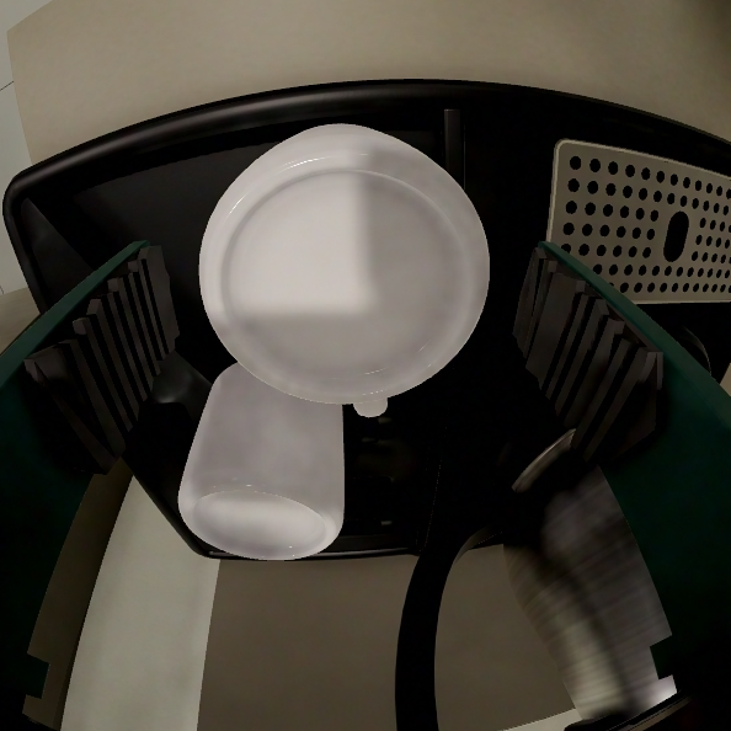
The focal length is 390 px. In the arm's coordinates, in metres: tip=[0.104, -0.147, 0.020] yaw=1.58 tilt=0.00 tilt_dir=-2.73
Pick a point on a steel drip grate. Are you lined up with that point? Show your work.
Steel drip grate: pixel (607, 218)
Going straight down, the gripper lands at: (345, 276)
Offset right in the image ≈ 0.108 m
Offset up in the image ≈ 0.010 m
Image right, in the arm's axes = (cos(yaw), sin(yaw)) = (cos(1.58), sin(1.58)) = (-0.009, 1.000)
Image up, in the arm's axes = (-sin(yaw), cos(yaw)) = (-1.000, -0.009)
Move = offset right * image right + offset up * image up = 0.108 * (-0.009, 1.000) + 0.010 * (-1.000, -0.009) = (-0.011, 0.108) m
Goal = tip + move = (0.104, -0.147) + (-0.011, 0.108) = (0.093, -0.039) m
Length of the move = sqrt((-0.011)^2 + 0.108^2) = 0.109 m
Lined up (within 0.02 m)? 0.109 >= 0.02, so no
